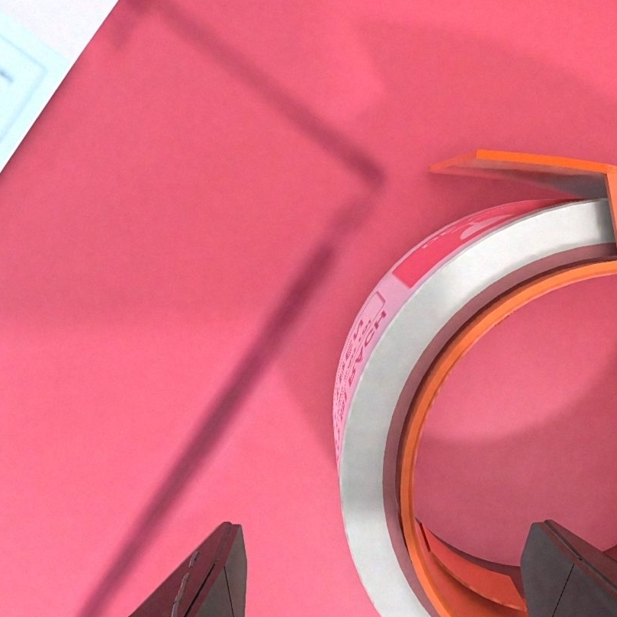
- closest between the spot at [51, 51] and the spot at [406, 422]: the spot at [406, 422]
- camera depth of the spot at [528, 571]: 0.116 meters
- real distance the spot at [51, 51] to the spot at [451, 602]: 0.138 meters
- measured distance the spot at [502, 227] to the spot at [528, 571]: 0.055 meters
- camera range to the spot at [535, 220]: 0.135 meters
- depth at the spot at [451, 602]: 0.141 meters
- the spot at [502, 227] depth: 0.136 meters
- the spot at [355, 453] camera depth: 0.140 meters
